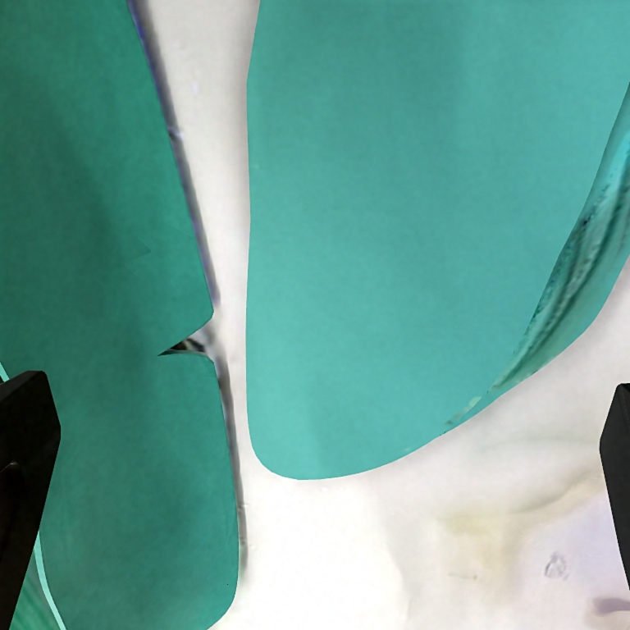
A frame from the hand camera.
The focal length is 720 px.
What's the camera's distance to the spot at pixel (x=99, y=623), in mm? Just the number.
=> 206
What's the camera's distance to the spot at pixel (x=619, y=417), in mm? Just the number.
=> 110
does the spot at pixel (x=139, y=263) exceed 400 millimeters in distance from the camera
(Y/N)
=> N.
If I'm looking through this camera, how far away is the spot at pixel (x=74, y=6), in mm? Just the number.
=> 144
How far away does the spot at pixel (x=161, y=349) sit from the point where this was shot, in mm? Just the number.
=> 194
Would you say the spot at pixel (x=184, y=457) sits under 500 millimeters away from the camera? (Y/N)
=> Y.
is the spot at pixel (x=261, y=393) further away than 300 millimeters from cam
(Y/N)
=> N.
